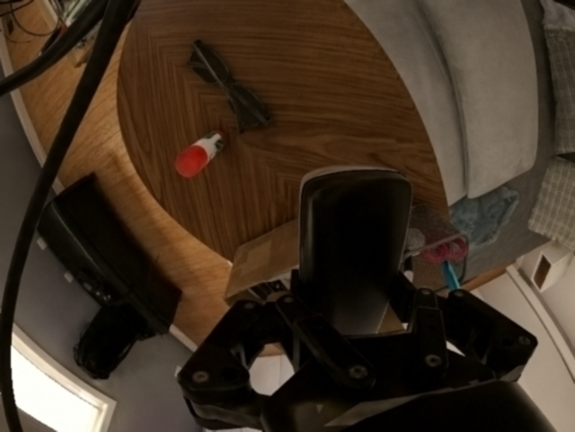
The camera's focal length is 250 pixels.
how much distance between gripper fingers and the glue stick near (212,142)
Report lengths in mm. Roughly 204 mm.
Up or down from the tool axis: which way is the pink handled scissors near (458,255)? Move the gripper down.
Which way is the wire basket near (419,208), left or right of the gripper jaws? Should be right.
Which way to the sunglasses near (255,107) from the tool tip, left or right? I'd say left.
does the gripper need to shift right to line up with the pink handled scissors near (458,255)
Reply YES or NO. YES.
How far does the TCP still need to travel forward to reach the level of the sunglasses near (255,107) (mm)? About 156 mm along the axis.
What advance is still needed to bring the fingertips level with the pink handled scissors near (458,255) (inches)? 2.7 in ahead.
